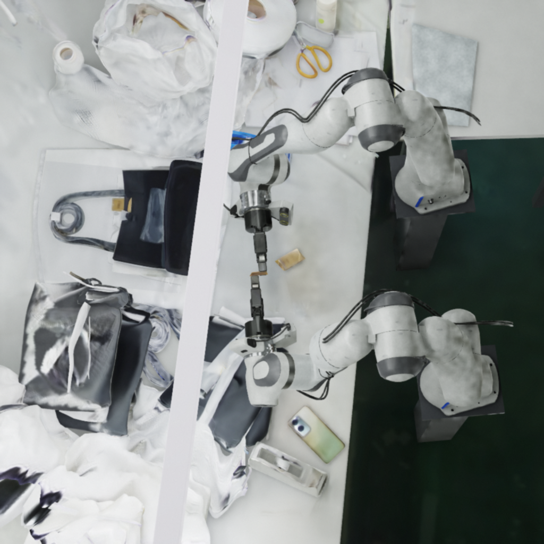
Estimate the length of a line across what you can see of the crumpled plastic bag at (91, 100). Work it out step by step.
Actual size ≈ 19.7 cm
Edges: (81, 132), (101, 71)
Apparent size = √((101 - 81)² + (132 - 71)²) = 64 px
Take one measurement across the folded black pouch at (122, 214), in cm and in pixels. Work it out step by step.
Actual size ≈ 32.4 cm
Edges: (115, 271), (128, 167)
Apparent size = √((128 - 115)² + (271 - 167)²) = 105 px
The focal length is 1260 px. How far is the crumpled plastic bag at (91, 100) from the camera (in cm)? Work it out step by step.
Depth = focal length · actual size / apparent size = 1260 · 19.7 / 64 = 387.8 cm
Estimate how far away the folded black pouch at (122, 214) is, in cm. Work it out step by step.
Depth = focal length · actual size / apparent size = 1260 · 32.4 / 105 = 388.8 cm
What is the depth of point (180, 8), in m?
3.724
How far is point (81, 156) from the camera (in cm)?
382.9
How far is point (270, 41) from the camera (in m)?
3.803
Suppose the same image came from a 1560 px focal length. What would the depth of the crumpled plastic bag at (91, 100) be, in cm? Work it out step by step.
Depth = focal length · actual size / apparent size = 1560 · 19.7 / 64 = 480.2 cm
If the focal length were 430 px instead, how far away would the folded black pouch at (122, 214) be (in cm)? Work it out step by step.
Depth = focal length · actual size / apparent size = 430 · 32.4 / 105 = 132.7 cm
